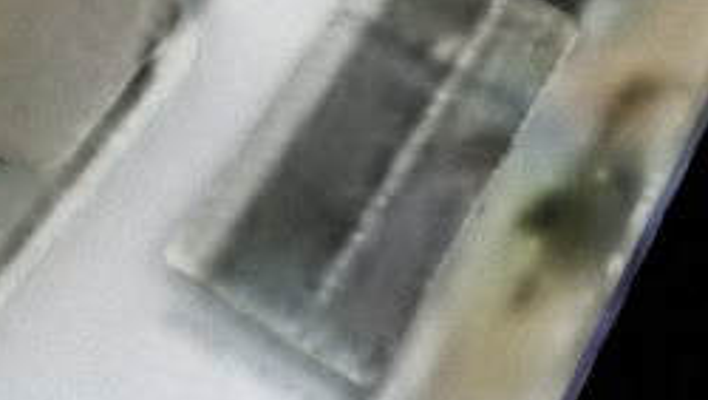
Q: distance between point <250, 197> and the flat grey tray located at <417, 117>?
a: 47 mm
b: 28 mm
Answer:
a: 47 mm
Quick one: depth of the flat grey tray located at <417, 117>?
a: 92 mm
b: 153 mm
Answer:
b: 153 mm
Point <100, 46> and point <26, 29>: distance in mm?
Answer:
19 mm
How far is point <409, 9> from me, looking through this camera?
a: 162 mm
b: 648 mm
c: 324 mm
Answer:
a: 162 mm
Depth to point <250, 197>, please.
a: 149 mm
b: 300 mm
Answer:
a: 149 mm
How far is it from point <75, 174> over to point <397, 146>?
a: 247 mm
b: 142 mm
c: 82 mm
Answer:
c: 82 mm
